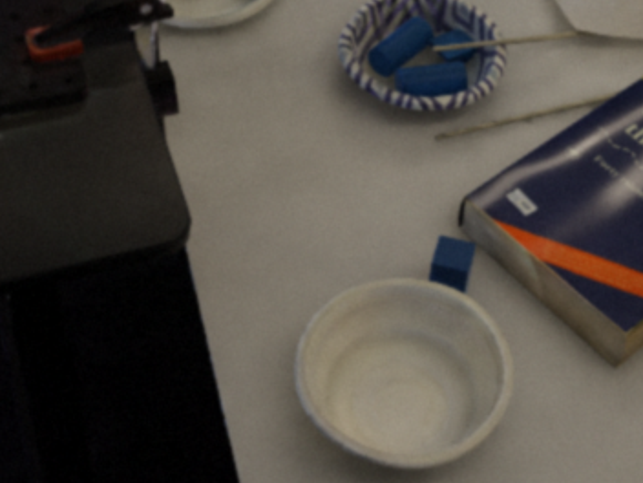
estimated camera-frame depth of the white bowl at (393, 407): 110 cm
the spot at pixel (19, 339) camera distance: 151 cm
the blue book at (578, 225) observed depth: 116 cm
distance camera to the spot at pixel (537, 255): 114 cm
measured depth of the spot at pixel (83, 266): 100 cm
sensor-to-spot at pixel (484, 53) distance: 131 cm
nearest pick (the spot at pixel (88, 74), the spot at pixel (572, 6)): the spot at pixel (88, 74)
